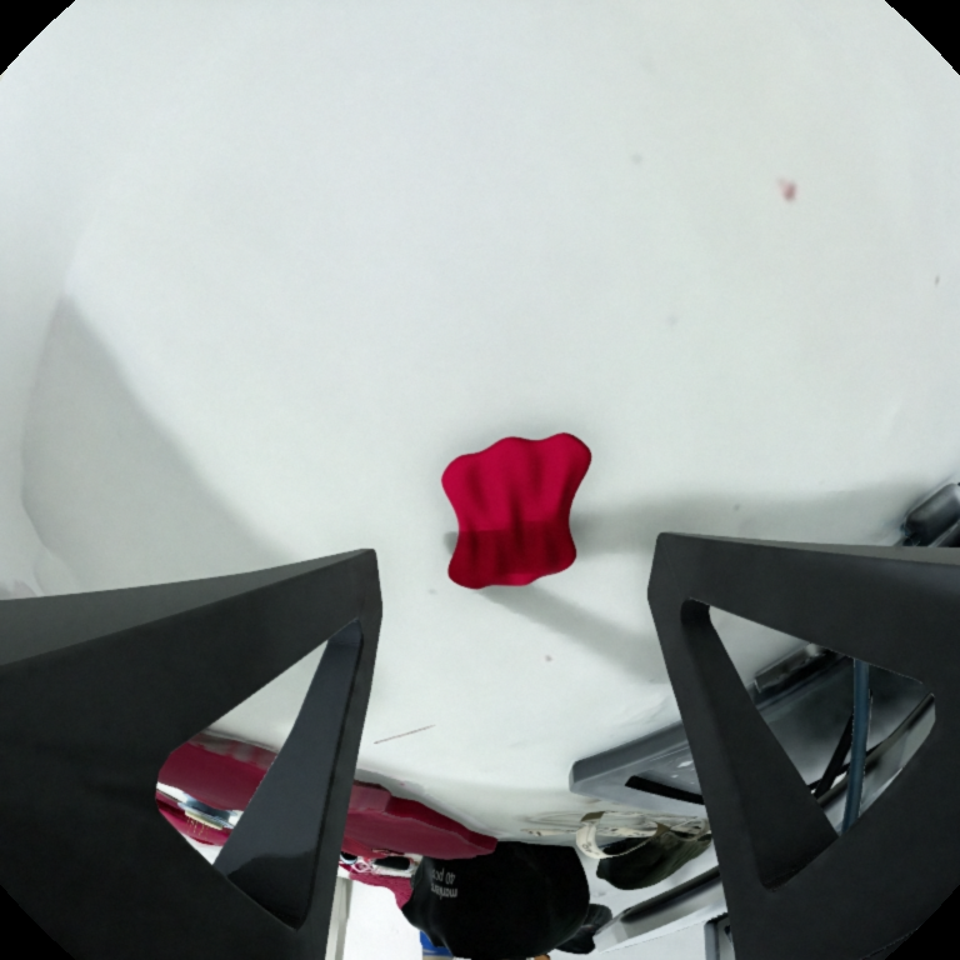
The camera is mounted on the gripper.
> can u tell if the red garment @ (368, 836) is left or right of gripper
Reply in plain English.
With respect to the fingers, the red garment @ (368, 836) is located on the left.
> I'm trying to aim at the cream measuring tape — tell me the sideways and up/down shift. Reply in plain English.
Getting the TCP in line with the cream measuring tape takes 5.3 cm to the right and 21.0 cm down.
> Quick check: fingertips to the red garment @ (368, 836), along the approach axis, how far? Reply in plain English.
The approach-axis offset between the TCP and the red garment @ (368, 836) is 6.8 cm.
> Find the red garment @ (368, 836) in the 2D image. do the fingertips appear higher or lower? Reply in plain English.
In the 2D image, the fingertips appear higher than the red garment @ (368, 836).
